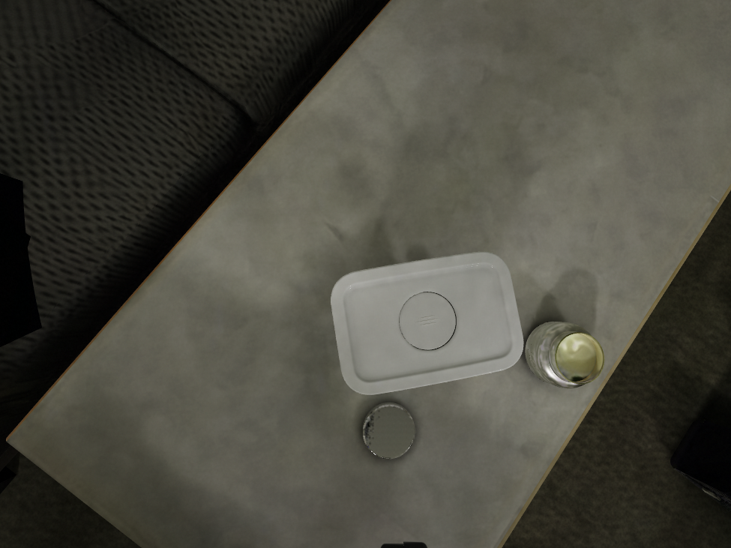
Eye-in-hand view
- distance camera to the spot at [103, 129] (centimetres): 55
- d(the round silver lid at [384, 441], the candle jar at [549, 358]) (centimetres): 22
- depth diff the spot at [301, 58] - the spot at [125, 350] (centimetres): 13
